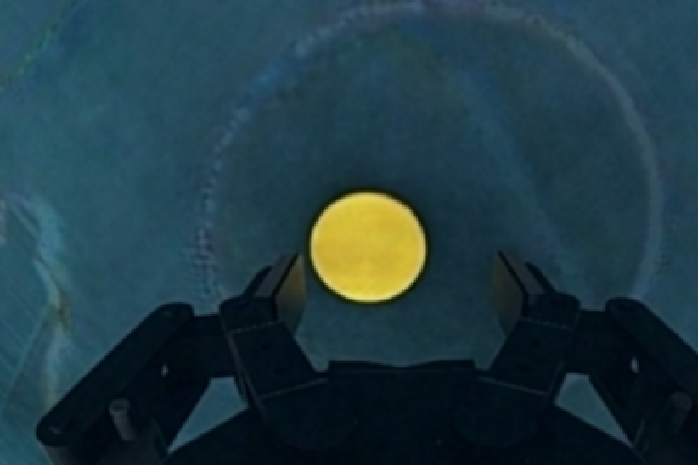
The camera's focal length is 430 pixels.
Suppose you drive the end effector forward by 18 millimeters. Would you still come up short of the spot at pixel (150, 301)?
Yes
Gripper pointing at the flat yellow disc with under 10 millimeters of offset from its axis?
No
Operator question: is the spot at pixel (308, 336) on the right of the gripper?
No
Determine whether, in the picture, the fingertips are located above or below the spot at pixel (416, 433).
Above
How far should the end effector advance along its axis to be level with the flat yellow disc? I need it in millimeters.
26
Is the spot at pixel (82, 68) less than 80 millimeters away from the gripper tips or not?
No
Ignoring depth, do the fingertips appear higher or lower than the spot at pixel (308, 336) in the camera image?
Higher
